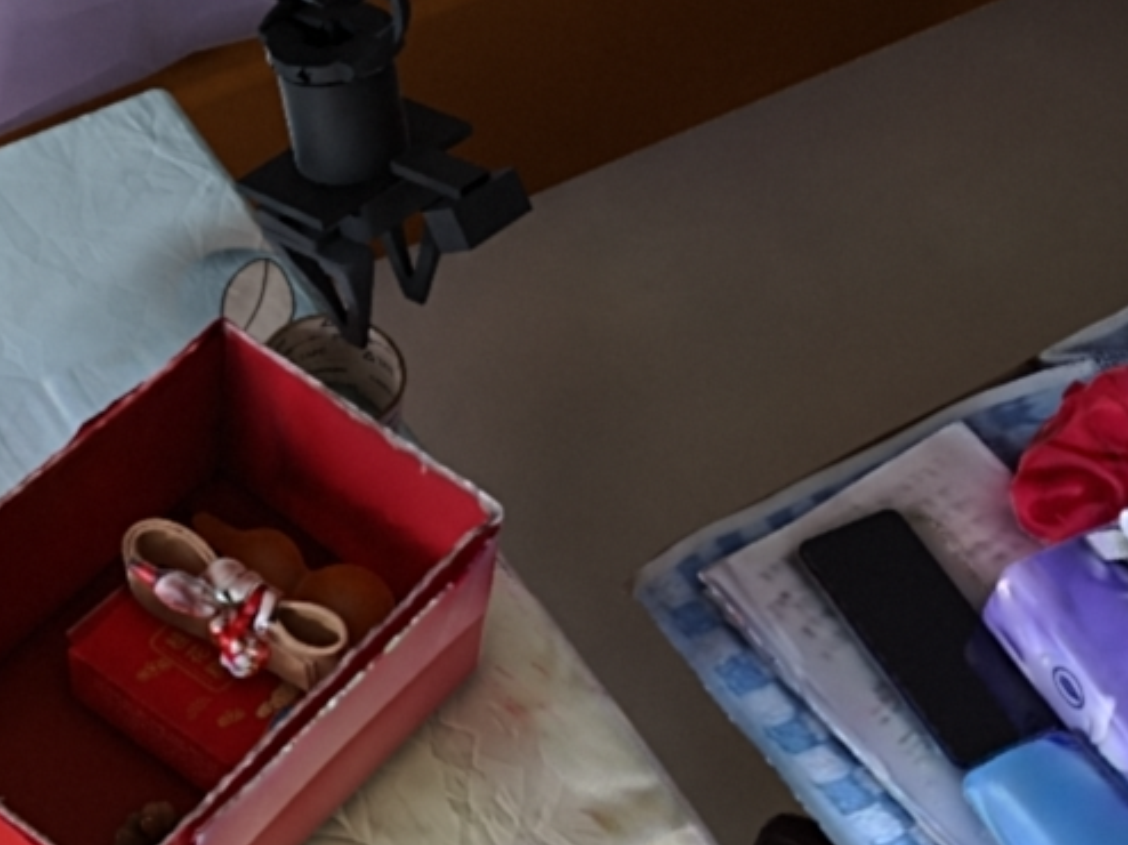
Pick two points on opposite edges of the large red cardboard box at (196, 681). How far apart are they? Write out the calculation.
Real span ≈ 21.6 cm
Endpoints: (7, 491), (330, 815)
Apparent span = √((330 - 7)² + (815 - 491)²) = 457 px
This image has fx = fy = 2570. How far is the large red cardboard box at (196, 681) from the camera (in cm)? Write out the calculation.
Depth = focal length · real span / apparent span = 2570 · 21.6 / 457 = 121.5 cm
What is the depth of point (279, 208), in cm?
125.2
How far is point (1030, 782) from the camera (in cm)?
126.8
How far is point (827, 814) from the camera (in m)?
1.293
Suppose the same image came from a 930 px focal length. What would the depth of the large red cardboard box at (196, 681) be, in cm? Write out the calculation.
Depth = focal length · real span / apparent span = 930 · 21.6 / 457 = 44.0 cm
